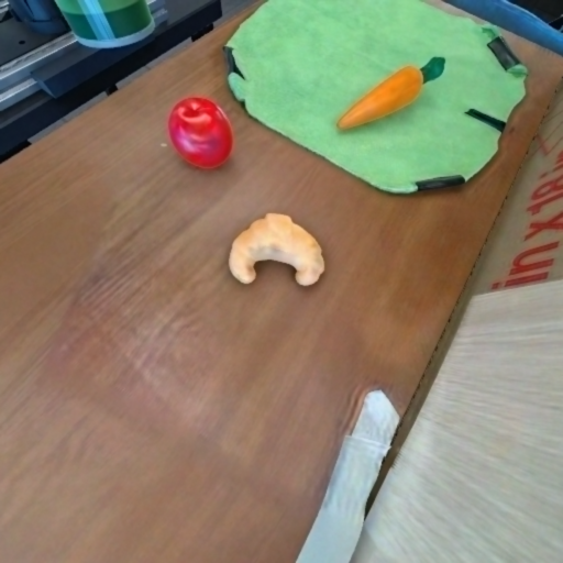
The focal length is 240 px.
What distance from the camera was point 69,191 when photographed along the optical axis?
0.583 ft

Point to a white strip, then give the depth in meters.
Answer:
(364,468), 0.133 meters

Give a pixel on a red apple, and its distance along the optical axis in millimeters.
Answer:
(203, 121), 155 millimeters

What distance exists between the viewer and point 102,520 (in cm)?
12.0

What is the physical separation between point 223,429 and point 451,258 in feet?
0.660

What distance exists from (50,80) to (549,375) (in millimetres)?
445

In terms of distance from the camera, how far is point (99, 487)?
0.124 m

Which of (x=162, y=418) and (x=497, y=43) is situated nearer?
(x=162, y=418)

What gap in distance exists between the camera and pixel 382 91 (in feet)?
0.670

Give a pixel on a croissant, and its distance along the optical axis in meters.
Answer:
[244, 252], 0.155 meters

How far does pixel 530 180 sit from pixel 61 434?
38.2 cm

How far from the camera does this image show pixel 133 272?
0.162 metres

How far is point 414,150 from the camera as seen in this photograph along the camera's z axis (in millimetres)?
216

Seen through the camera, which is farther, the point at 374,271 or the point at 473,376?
the point at 374,271

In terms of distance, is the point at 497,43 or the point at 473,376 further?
the point at 497,43

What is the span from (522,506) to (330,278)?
12.9 cm

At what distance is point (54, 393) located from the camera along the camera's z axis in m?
0.136

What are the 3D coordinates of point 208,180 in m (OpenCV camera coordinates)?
(-0.059, -0.081, 0.190)

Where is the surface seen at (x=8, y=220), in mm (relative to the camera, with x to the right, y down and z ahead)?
(-193, -43, 167)

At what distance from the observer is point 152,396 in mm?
139

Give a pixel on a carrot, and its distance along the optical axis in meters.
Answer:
[388,96], 0.205 meters
